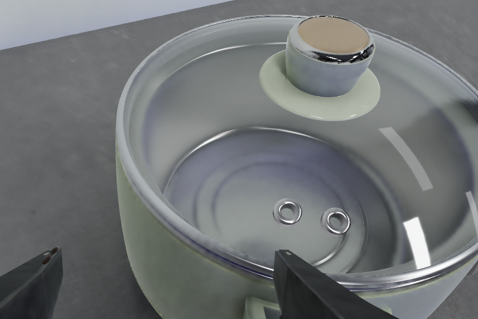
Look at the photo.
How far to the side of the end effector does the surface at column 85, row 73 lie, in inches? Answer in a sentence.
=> With respect to the gripper tips, the lateral displacement of the surface at column 85, row 73 is 4.4 inches to the left.
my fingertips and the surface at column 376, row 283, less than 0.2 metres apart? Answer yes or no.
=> yes
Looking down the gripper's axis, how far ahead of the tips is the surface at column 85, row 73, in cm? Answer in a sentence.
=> The remaining forward travel before the fingers are even with the surface at column 85, row 73 is 43.1 centimetres.
